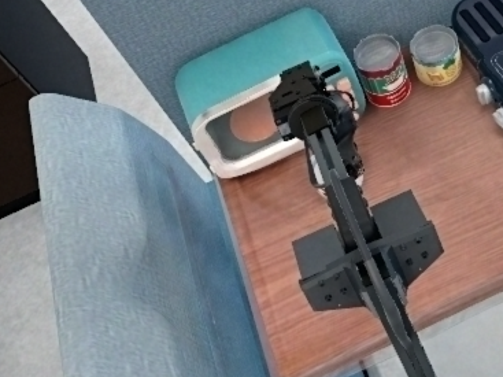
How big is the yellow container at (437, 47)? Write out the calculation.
Physical size ≈ 8.6 cm
Edge pixels: (430, 26), (442, 86)
Size in the image = √((442 - 430)² + (86 - 26)²) = 61 px
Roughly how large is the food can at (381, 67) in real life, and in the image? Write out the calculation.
Physical size ≈ 10.3 cm
Edge pixels: (369, 35), (396, 104)
Size in the image = √((396 - 369)² + (104 - 35)²) = 74 px
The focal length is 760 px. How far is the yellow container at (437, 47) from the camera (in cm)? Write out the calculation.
Distance from the camera = focal length · physical size / size in the image = 760 · 8.6 / 61 = 107.1 cm
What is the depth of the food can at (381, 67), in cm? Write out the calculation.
Distance from the camera = focal length · physical size / size in the image = 760 · 10.3 / 74 = 105.8 cm
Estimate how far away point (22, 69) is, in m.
1.77
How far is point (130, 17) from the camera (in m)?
0.93
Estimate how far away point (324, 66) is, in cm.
94.9
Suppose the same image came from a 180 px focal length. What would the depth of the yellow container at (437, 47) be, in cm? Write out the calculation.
Distance from the camera = focal length · physical size / size in the image = 180 · 8.6 / 61 = 25.4 cm
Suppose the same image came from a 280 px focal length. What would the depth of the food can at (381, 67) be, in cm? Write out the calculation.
Distance from the camera = focal length · physical size / size in the image = 280 · 10.3 / 74 = 39.0 cm
